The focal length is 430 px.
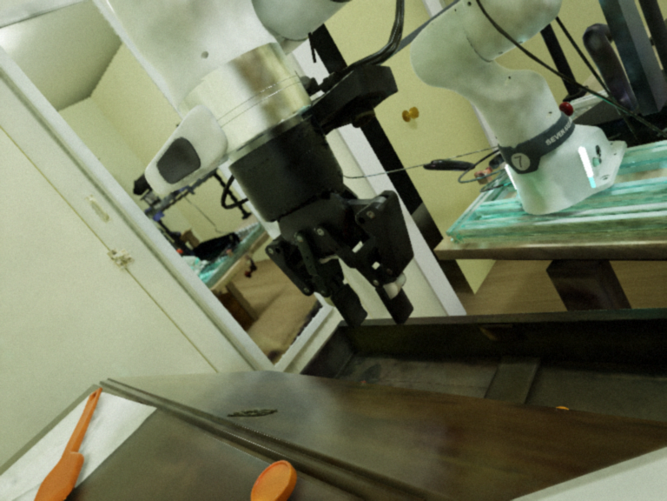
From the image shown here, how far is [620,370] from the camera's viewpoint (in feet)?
2.054

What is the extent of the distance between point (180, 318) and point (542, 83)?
1108 millimetres

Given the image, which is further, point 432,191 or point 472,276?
point 472,276

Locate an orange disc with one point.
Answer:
(263,490)

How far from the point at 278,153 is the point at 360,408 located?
299 millimetres

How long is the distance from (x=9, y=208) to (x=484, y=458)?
122.2 cm

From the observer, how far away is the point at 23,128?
110.3 centimetres

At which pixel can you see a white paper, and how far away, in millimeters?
[119,420], 538 millimeters

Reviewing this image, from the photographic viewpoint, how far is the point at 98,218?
1.191 metres

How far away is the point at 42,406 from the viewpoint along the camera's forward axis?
3.539ft

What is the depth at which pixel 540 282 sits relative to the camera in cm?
201.3

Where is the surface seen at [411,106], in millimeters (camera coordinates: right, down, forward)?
(367, -678, 2043)

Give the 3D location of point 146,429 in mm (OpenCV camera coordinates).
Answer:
(-204, 195, 473)

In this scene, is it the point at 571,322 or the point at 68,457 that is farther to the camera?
the point at 571,322

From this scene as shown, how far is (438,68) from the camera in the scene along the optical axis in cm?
74.0

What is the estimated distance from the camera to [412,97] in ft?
6.734

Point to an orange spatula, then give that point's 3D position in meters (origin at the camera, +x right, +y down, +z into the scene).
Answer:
(56, 484), at (-0.293, 0.247, 0.459)

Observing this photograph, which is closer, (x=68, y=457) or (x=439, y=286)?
(x=68, y=457)

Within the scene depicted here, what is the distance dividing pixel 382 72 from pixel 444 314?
6.052ft

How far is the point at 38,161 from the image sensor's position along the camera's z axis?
3.663 feet
